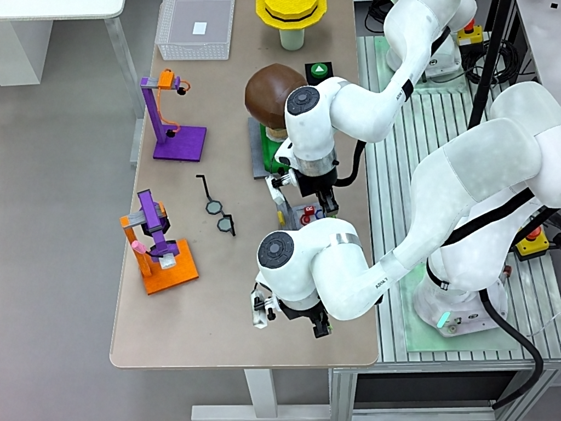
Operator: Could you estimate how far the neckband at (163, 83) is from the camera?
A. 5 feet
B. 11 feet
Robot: A
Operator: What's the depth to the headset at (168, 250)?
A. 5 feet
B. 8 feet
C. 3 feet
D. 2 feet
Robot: A
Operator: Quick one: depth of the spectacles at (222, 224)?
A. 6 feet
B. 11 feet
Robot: A
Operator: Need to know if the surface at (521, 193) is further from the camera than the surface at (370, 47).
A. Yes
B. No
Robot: B
